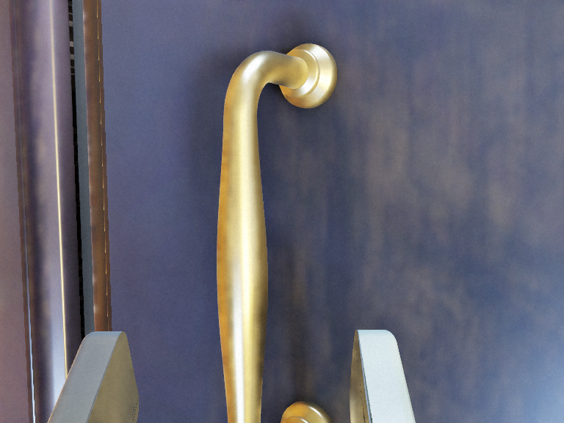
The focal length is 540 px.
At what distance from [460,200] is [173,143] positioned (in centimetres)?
9.0

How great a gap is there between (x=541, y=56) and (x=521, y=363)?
2.59 inches

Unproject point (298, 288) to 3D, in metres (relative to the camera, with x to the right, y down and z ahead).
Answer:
(0.005, 0.021, 0.148)

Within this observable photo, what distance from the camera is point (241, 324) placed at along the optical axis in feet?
0.379

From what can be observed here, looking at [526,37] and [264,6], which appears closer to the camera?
[526,37]

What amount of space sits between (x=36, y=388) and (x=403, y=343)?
6.21 inches

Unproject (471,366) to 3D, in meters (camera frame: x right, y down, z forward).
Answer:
(0.043, 0.036, 0.124)

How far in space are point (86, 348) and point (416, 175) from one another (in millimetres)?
81

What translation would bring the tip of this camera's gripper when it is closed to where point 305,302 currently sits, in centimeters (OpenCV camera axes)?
(1.4, -0.4, 4.8)

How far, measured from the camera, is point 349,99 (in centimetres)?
13.5

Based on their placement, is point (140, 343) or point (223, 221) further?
point (140, 343)

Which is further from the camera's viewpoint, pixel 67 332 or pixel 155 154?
pixel 67 332

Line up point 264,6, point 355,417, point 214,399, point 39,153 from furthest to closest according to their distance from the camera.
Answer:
point 39,153, point 214,399, point 264,6, point 355,417

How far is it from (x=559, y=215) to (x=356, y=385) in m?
0.058

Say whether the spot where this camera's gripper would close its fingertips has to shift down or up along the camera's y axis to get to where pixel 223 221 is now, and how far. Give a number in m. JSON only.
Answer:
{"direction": "up", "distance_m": 0.026}

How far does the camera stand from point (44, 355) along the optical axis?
213 mm

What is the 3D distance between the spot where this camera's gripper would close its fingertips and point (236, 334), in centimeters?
1.7

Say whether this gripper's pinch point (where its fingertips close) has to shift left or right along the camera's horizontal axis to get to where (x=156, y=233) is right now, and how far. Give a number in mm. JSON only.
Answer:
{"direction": "left", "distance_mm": 34}

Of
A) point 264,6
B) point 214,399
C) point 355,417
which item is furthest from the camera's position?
point 214,399

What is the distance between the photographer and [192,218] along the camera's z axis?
6.58 inches

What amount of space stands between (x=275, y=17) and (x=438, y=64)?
47mm

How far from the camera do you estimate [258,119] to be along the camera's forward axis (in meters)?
0.151

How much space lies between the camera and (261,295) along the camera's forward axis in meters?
0.117

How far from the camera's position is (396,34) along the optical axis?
127 mm

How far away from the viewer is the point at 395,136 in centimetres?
13.0

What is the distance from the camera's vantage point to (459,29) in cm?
12.0

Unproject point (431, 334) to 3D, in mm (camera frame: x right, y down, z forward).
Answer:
(36, 29, 129)
